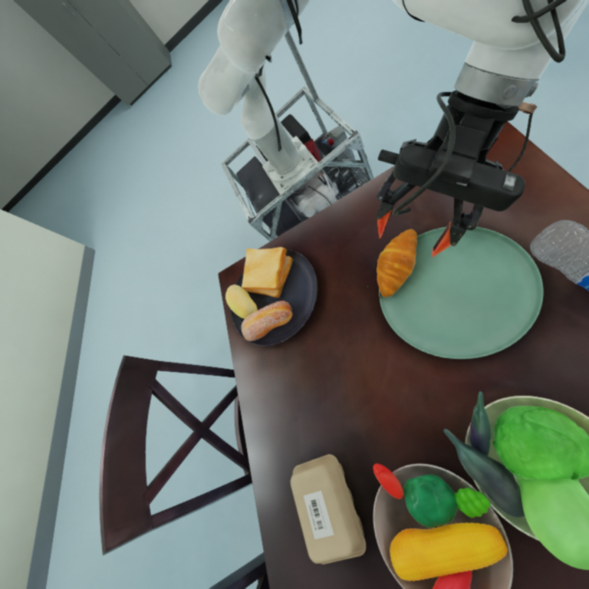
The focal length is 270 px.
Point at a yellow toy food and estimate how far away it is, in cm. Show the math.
Location: (428, 544)
Endpoints: (391, 558), (503, 539)
Apparent size = √((503 - 391)² + (558 - 539)²) = 114 px
Physical size ≈ 14.7 cm
Depth = focal length · physical size / apparent size = 270 · 14.7 / 114 = 34.8 cm
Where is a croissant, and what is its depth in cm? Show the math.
Location: (401, 267)
Endpoints: (378, 285), (417, 236)
Apparent size = √((417 - 378)² + (285 - 236)²) = 63 px
Physical size ≈ 12.5 cm
Depth = focal length · physical size / apparent size = 270 · 12.5 / 63 = 53.6 cm
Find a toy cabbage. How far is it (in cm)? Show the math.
Location: (547, 445)
Endpoints: (540, 406), (540, 478)
Apparent size = 478 - 406 = 72 px
Physical size ≈ 8.8 cm
Depth = focal length · physical size / apparent size = 270 · 8.8 / 72 = 33.0 cm
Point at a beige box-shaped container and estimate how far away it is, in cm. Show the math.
Location: (317, 488)
Endpoints: (298, 516), (353, 502)
Apparent size = √((353 - 298)² + (516 - 502)²) = 57 px
Physical size ≈ 9.6 cm
Depth = focal length · physical size / apparent size = 270 · 9.6 / 57 = 45.5 cm
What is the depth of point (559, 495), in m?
0.308
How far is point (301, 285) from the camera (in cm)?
68.8
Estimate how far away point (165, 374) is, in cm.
190.3
